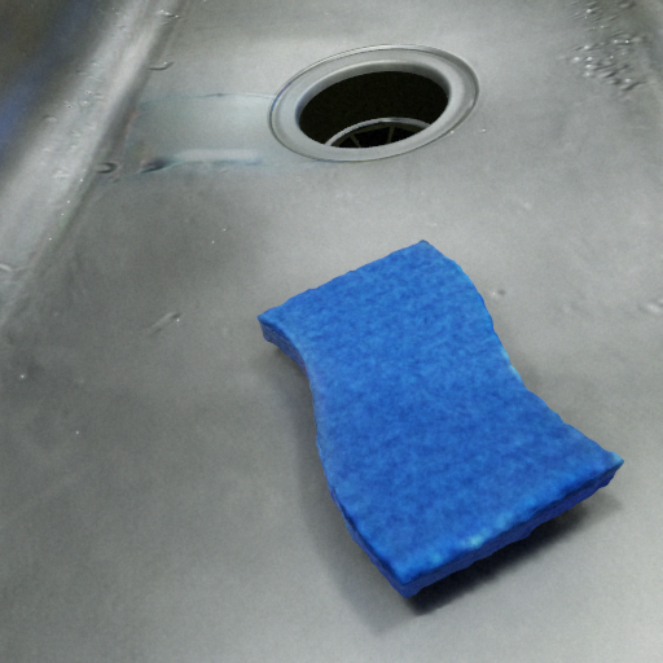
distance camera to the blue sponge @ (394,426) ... 184 millimetres
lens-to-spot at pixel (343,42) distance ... 412 millimetres
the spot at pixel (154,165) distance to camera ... 346 millimetres
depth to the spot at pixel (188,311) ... 271 millimetres
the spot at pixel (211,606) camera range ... 186 millimetres
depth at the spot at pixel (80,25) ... 409 millimetres
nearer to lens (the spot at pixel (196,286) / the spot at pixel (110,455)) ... the spot at pixel (110,455)
